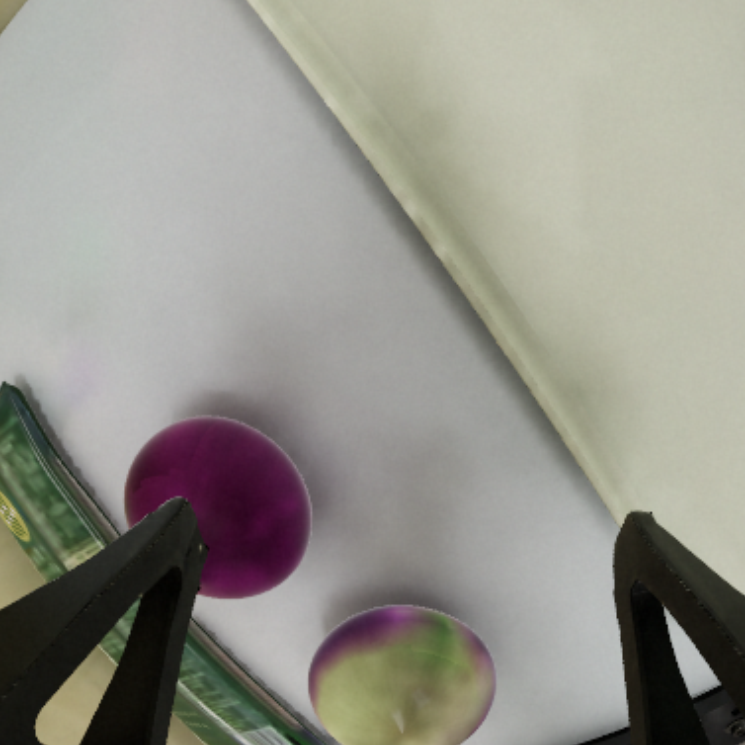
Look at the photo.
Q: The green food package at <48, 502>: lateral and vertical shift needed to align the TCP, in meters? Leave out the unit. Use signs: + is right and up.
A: (-0.189, -0.101)
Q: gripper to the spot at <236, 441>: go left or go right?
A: left
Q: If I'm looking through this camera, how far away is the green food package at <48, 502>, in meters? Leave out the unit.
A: 0.204
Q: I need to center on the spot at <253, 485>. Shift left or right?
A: left
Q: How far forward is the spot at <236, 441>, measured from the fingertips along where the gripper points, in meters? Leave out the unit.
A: 0.056
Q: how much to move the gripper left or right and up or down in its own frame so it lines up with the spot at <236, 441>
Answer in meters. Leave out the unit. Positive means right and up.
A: (-0.059, -0.029)
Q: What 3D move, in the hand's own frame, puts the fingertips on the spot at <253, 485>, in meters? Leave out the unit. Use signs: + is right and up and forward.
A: (-0.050, -0.036, 0.044)
